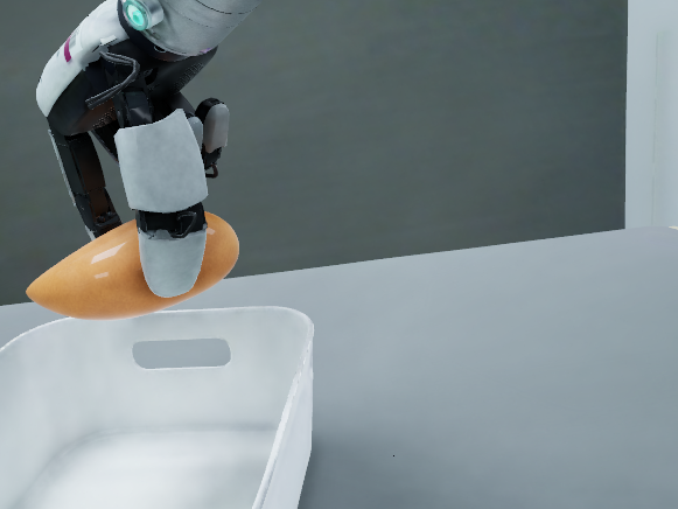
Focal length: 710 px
The range offset of the spot at pixel (419, 242) beyond the spot at pixel (250, 379) is 568mm.
Of the spot at pixel (235, 106) and the spot at pixel (434, 476), the camera is closer to the spot at pixel (434, 476).
In the depth comparison of the spot at pixel (154, 124) and the spot at pixel (222, 113), the closer one is the spot at pixel (154, 124).
The camera depth at the spot at pixel (607, 51) is 1028mm.
